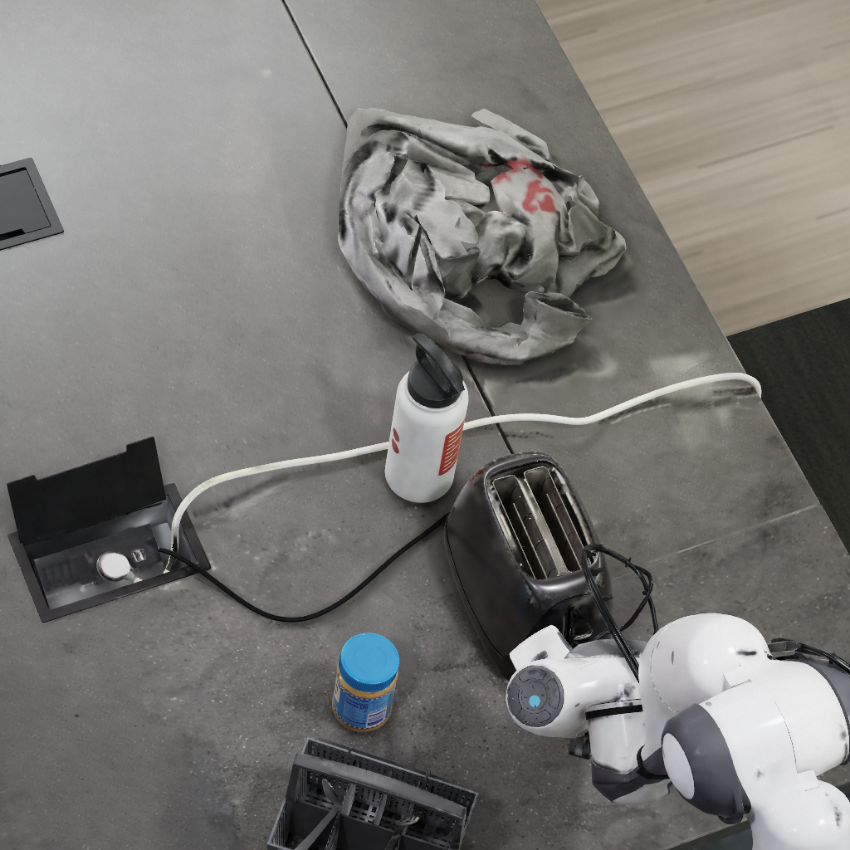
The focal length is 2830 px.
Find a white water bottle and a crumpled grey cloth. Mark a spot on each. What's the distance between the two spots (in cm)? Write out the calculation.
White water bottle: pixel (429, 442), depth ≈ 357.3 cm
Crumpled grey cloth: pixel (422, 219), depth ≈ 382.2 cm
Difference in the image plane ≈ 30.0 cm
Depth difference = 382.2 - 357.3 = 24.9 cm
Straight-line distance = √(difference in the image plane² + depth difference²) = √(30.0² + 24.9²) = 39.0 cm
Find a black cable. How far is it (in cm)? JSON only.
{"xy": [354, 593], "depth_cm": 361.1}
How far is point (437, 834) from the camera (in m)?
3.450
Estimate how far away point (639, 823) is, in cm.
348.6
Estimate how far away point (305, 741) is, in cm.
337.5
